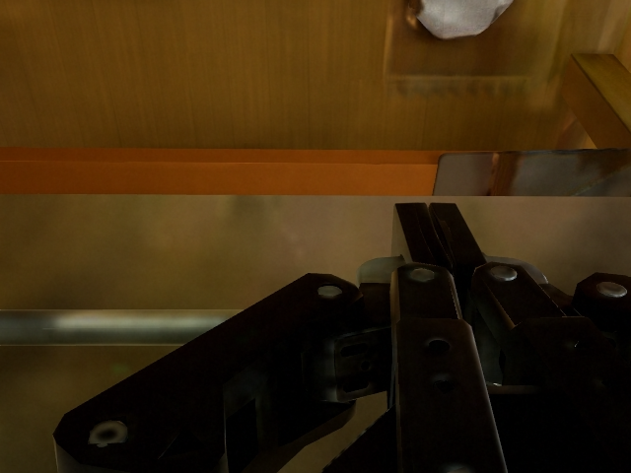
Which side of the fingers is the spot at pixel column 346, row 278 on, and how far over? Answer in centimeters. 1.8 cm to the left.
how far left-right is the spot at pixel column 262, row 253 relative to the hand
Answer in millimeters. 45 mm to the left.
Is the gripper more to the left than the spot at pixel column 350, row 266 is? No.
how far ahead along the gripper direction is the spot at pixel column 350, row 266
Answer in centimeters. 3.2 cm.
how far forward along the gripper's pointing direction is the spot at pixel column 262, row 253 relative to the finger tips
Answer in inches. 1.5 in.
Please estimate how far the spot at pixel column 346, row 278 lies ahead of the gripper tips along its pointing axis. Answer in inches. 1.0 in.
